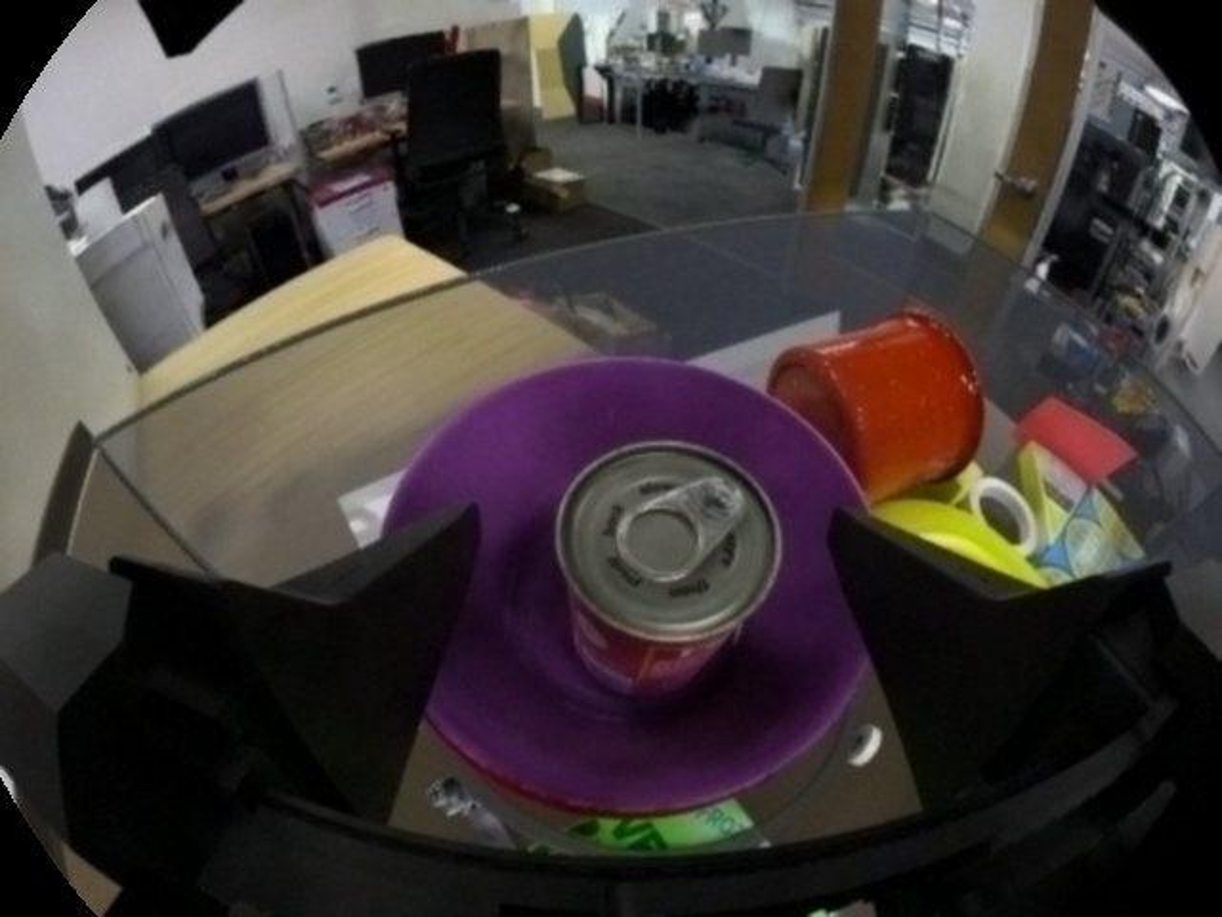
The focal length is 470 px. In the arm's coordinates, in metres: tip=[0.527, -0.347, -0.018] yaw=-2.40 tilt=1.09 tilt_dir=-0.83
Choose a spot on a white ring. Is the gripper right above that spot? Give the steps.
White ring: at (1012, 495)
Where the gripper would land: (659, 535)
Gap right in the image ~ 0.229 m
Gap up in the image ~ 0.067 m
Image right, in the arm's axes = (cos(yaw), sin(yaw)) = (cos(-2.40), sin(-2.40)) = (-0.737, -0.675)
Image up, in the arm's axes = (-sin(yaw), cos(yaw)) = (0.675, -0.737)
Move = gap right * image right + gap up * image up = 0.229 * (-0.737, -0.675) + 0.067 * (0.675, -0.737) = (-0.124, -0.204) m
Goal = tip + move = (0.527, -0.347) + (-0.124, -0.204) = (0.403, -0.551) m
Distance to move = sqrt((-0.124)**2 + (-0.204)**2) = 0.239 m
Lined up (within 0.02 m)? 0.239 >= 0.02, so no
